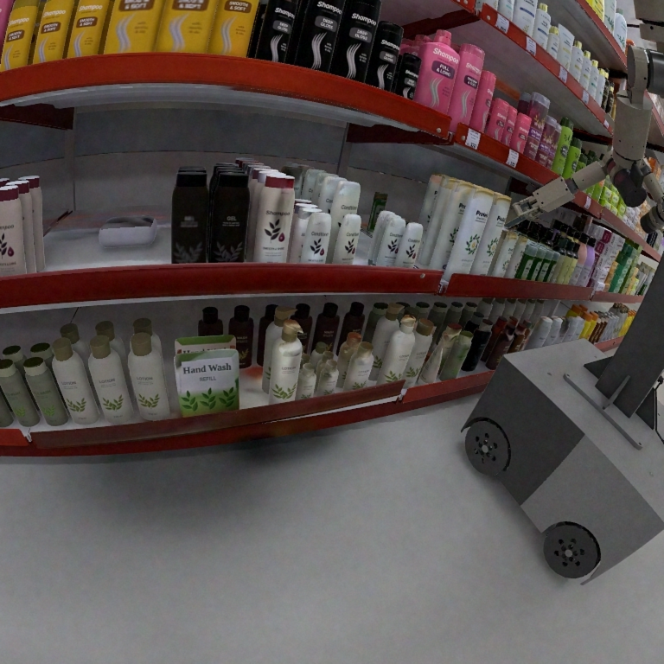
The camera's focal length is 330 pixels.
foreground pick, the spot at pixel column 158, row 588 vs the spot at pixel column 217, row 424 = the spot at pixel column 158, row 588
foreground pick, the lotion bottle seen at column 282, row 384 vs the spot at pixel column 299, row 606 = the spot at pixel column 299, row 606
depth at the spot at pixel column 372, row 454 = 0.75 m
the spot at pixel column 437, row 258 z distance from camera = 0.69 m
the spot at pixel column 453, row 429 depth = 0.87 m
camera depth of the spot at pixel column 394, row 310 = 0.75 m
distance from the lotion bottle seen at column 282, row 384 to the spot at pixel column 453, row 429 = 0.53 m
